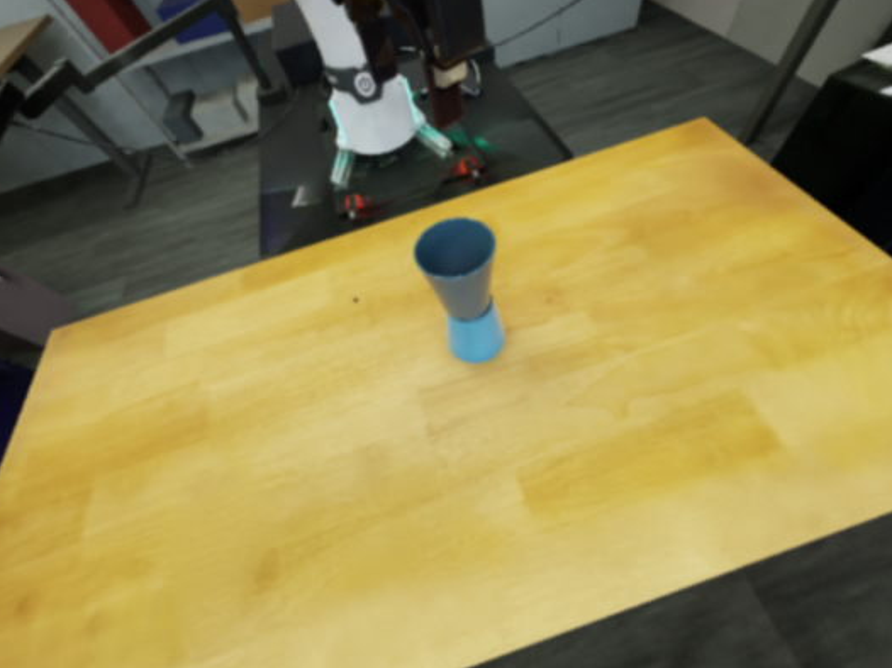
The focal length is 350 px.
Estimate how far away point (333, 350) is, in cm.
49.2
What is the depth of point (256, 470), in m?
0.422
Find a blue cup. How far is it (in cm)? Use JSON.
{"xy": [484, 338], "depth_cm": 41.3}
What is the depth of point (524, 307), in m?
0.482
